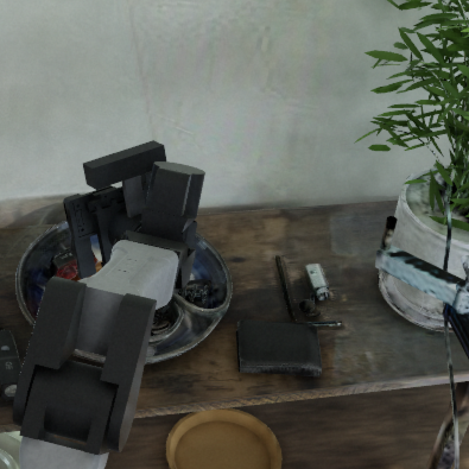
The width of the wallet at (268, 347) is 0.4 feet.
